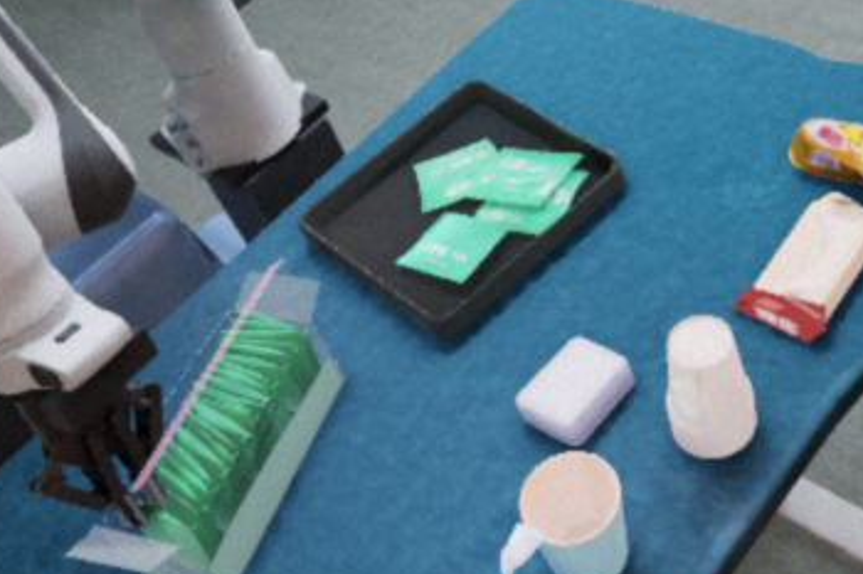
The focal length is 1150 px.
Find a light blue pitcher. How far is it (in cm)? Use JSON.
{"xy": [551, 508], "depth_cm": 92.5}
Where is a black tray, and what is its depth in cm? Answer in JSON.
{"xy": [385, 188], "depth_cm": 136.2}
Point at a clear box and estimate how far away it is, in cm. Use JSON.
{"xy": [237, 506], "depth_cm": 101.6}
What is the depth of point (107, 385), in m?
0.88
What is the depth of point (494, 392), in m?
1.09
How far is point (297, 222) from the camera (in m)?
1.37
